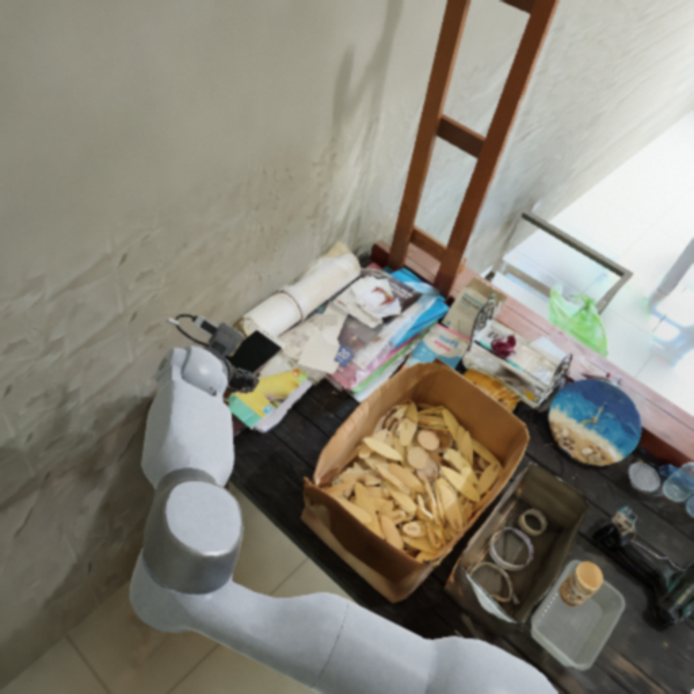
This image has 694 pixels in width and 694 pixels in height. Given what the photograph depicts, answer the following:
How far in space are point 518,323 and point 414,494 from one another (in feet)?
2.119

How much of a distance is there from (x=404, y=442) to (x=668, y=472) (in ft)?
2.018

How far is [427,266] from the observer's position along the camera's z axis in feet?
5.676

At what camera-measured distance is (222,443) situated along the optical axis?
76.6cm

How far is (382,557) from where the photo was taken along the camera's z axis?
1.010m

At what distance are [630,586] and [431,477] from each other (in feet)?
1.443

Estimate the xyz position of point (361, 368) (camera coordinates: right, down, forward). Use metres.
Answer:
(0.033, 0.049, 1.421)

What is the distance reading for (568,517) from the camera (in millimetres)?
1232

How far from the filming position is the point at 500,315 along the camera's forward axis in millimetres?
1641

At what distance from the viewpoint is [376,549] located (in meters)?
1.014

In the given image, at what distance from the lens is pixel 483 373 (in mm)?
1435

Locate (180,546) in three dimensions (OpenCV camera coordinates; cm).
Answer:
(-15.0, 18.1, 55.6)

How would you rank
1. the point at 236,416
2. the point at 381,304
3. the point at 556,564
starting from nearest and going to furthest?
the point at 556,564
the point at 236,416
the point at 381,304

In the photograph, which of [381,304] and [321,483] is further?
[381,304]

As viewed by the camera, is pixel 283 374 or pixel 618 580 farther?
pixel 283 374

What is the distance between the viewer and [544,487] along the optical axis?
1234 mm

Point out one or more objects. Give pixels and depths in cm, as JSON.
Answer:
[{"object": "loose white papers", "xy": [327, 339], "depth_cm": 145.3}, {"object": "translucent plastic container", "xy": [584, 625], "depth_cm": 114.3}, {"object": "grey bin", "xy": [559, 504], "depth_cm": 123.6}, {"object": "cardboard box", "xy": [354, 542], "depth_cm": 102.8}, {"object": "blue beach clock", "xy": [607, 423], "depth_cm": 139.5}]

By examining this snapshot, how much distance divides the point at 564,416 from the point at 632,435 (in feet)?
0.489
